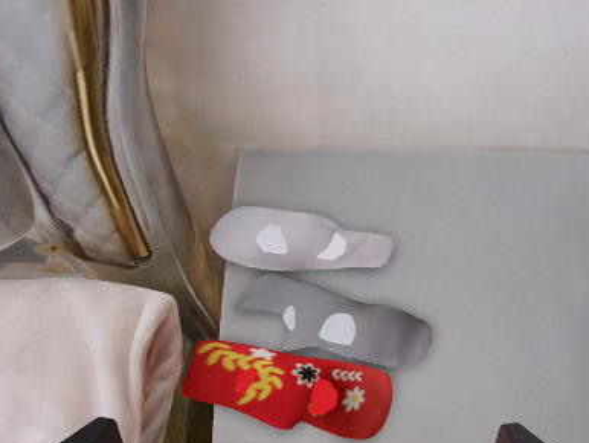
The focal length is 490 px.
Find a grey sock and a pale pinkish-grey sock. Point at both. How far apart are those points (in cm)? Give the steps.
Grey sock: pixel (373, 338), depth ≈ 38.7 cm
Pale pinkish-grey sock: pixel (302, 246), depth ≈ 42.9 cm
Gap across the image ≈ 9.2 cm
Depth gap = 42.9 − 38.7 = 4.2 cm
Distance = √(gap across the image² + depth gap²) = √(9.2² + 4.2²) = 10.1 cm
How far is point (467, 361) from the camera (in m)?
0.381
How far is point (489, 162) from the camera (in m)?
0.487
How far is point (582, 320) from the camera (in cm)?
39.7
